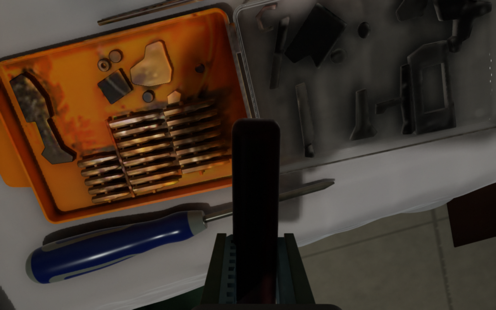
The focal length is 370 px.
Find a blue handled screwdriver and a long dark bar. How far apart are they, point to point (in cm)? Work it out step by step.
Blue handled screwdriver: at (109, 245), depth ≈ 20.3 cm
Long dark bar: at (249, 152), depth ≈ 11.9 cm
Offset in the image plane ≈ 9.1 cm
Depth offset = 20.3 - 11.9 = 8.4 cm
Distance = √(offset in the image plane² + depth offset²) = √(9.1² + 8.4²) = 12.4 cm
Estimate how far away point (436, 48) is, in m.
0.183
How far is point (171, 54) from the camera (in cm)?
18.8
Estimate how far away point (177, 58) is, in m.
0.188
